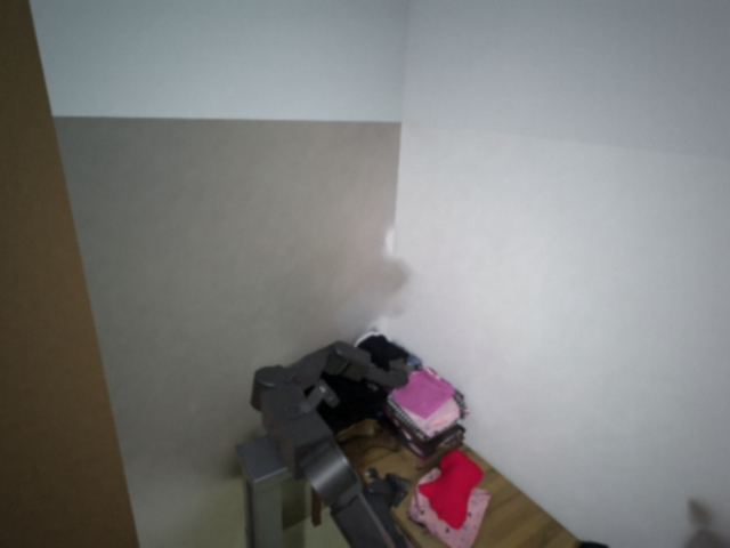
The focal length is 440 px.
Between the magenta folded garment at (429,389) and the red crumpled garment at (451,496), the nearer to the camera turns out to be the red crumpled garment.
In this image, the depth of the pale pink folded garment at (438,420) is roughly 1.79 meters.
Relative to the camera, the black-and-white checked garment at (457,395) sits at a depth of 1.93 meters.
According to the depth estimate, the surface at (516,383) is 1.69 meters from the camera.
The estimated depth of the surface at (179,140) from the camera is 1.50 meters.
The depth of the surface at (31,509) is 1.62 meters.
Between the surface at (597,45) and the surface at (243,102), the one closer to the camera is the surface at (597,45).
